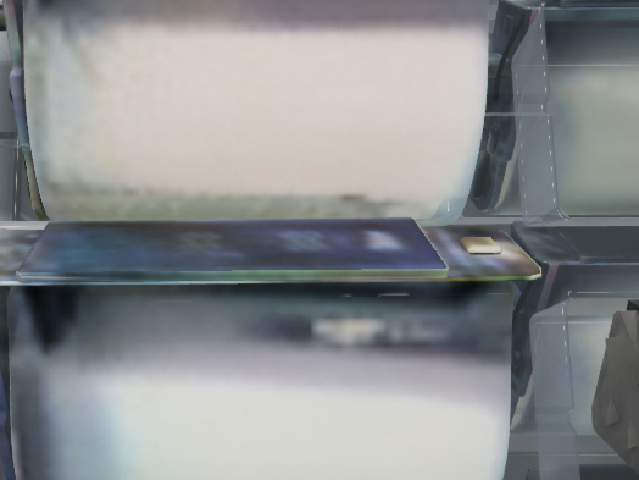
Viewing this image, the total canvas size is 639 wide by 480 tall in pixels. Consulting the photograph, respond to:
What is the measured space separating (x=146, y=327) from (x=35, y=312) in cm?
1.5

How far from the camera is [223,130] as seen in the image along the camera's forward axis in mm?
92

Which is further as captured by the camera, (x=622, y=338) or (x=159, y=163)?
(x=159, y=163)

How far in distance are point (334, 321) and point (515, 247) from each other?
27 mm

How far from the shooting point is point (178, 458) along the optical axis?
82mm

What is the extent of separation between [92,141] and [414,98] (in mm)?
47

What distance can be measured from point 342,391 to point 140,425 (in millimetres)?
27

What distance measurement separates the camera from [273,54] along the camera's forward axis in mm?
92

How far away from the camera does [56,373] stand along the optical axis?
0.261 ft

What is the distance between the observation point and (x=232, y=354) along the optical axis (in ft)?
0.272

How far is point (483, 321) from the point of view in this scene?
88 mm

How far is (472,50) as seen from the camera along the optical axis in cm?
9.6

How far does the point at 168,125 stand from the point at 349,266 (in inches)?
1.35

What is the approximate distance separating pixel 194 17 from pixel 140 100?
14 mm

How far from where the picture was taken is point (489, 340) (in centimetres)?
8.8

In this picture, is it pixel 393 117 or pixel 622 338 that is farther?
pixel 393 117

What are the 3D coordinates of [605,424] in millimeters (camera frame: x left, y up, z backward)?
(-31, -20, -74)

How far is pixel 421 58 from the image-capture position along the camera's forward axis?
9.5cm

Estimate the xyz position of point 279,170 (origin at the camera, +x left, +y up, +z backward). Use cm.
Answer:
(0.6, 1.0, -9.7)

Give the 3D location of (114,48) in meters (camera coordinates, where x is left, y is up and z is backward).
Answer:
(0.029, 0.027, -0.089)
